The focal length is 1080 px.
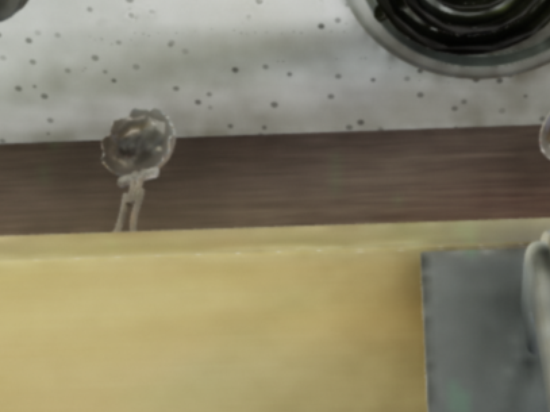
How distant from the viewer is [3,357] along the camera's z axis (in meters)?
0.300

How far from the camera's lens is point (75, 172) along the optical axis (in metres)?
0.555

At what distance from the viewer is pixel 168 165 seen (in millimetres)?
551

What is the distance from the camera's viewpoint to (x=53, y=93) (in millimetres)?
553

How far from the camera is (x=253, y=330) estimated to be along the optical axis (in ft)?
0.940

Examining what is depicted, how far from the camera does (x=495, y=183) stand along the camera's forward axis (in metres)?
0.516

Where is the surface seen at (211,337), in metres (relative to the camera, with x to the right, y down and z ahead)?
(-0.017, 0.035, 0.289)

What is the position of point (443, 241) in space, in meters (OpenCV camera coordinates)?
(0.041, 0.009, 0.262)

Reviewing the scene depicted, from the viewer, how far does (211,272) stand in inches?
10.72

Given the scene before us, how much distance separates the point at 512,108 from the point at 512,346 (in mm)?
318

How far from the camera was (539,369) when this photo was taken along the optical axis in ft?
0.762

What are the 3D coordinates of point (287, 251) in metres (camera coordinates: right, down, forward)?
(0.003, 0.011, 0.266)

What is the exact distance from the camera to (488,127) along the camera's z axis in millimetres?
547
